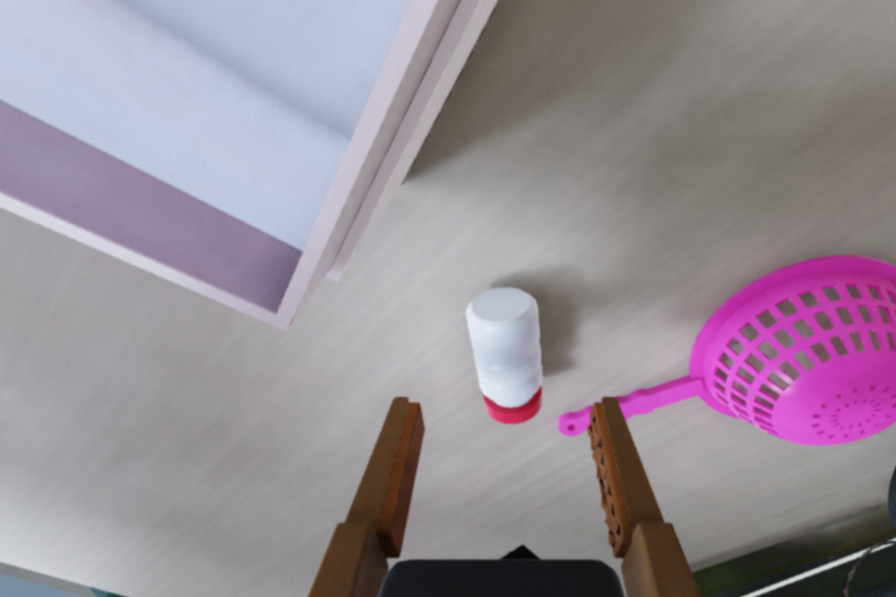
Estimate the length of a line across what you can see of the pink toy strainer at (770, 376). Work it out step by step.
Real size ≈ 5.4 cm
Endpoints: (770, 272), (770, 433)
Size in the image = 433 − 272 = 161 px
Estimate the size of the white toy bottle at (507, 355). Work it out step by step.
Real size ≈ 4.7 cm
Endpoints: (498, 287), (517, 423)
Size in the image = √((517 − 498)² + (423 − 287)²) = 137 px
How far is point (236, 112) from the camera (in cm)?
8.3
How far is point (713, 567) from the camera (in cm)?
23.7
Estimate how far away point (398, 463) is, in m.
0.097
